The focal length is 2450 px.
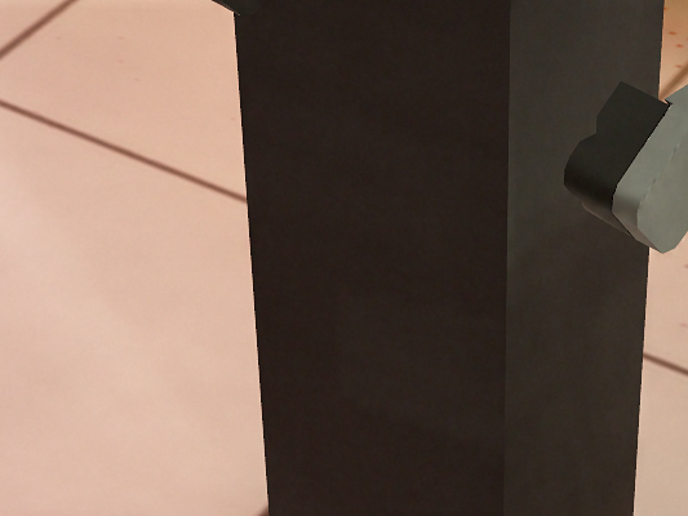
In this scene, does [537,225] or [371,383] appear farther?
[371,383]

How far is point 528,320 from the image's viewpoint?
43.60 inches

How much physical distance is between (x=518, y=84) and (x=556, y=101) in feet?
0.145

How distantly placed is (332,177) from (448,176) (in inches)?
2.59

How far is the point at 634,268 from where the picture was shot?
3.939 feet

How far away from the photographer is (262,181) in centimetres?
112.7

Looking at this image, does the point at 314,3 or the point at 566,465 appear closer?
the point at 314,3

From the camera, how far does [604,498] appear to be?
127.6 centimetres

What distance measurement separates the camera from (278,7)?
105.8cm

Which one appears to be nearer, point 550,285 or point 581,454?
point 550,285

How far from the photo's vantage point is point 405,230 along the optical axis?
3.576 ft

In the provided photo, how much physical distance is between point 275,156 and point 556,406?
7.38 inches

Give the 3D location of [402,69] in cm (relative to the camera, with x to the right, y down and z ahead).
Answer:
(2.5, -8.0, 103.6)

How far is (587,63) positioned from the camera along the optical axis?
1.068 metres

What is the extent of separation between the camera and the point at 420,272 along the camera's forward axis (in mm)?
1100

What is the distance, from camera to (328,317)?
115.4cm

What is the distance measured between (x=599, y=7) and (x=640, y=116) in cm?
70.4

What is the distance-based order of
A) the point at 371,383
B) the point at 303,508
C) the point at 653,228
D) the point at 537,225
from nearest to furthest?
the point at 653,228 → the point at 537,225 → the point at 371,383 → the point at 303,508

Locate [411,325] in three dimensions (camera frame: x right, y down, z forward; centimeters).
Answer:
(3.1, 3.1, 112.4)

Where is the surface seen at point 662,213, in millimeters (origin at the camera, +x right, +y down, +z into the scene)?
(47, -7, 363)

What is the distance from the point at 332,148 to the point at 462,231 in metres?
0.070

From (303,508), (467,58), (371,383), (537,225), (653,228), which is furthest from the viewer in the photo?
(303,508)

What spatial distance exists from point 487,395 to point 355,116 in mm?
148
